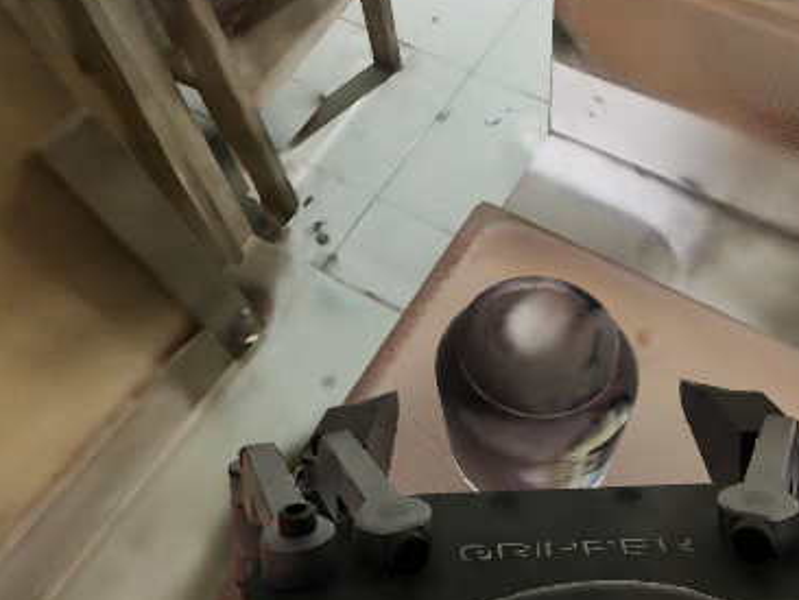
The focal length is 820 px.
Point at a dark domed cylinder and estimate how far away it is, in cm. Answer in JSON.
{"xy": [531, 363], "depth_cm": 18.9}
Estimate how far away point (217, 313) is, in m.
1.316
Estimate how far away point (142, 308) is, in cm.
120.7
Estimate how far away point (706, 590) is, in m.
0.105
